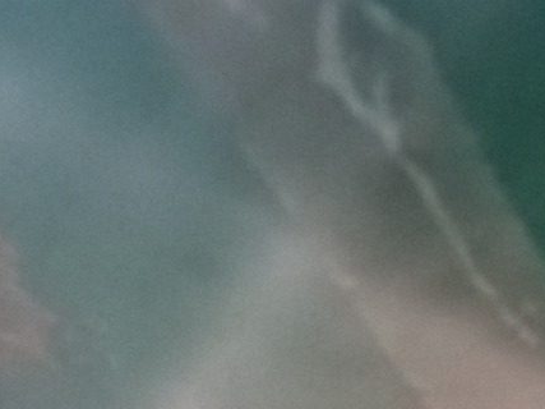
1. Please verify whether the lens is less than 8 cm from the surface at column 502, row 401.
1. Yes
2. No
2
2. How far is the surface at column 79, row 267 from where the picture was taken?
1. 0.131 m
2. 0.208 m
1
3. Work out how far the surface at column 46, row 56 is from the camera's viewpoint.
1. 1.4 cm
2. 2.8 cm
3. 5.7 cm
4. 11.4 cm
4
